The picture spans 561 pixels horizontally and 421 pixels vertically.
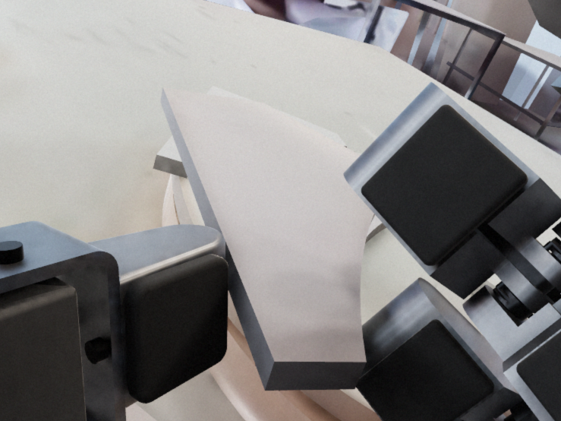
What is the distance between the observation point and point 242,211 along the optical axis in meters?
0.12

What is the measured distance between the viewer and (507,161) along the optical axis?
7.8 centimetres

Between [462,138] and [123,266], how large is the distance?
0.191 feet

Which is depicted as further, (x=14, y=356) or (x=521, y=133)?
(x=521, y=133)

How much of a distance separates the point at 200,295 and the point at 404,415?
44 millimetres

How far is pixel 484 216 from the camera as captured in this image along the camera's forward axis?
7.9cm

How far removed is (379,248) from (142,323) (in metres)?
0.27

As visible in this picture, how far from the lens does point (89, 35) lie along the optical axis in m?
0.64

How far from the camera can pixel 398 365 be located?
3.79 inches

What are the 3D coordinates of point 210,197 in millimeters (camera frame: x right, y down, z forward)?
(-16, -3, 122)

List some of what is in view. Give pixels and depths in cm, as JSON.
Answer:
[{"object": "flat grey offcut", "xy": [287, 175], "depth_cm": 14.9}]

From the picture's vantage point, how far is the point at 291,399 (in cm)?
22.3

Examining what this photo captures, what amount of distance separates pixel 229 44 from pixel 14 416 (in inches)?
33.06

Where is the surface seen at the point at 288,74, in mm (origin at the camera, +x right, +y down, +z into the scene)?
(12, -217, 822)

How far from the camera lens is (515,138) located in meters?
1.02

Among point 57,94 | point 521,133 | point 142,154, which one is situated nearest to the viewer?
point 142,154

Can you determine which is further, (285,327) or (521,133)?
(521,133)

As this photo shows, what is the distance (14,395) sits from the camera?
0.07 m
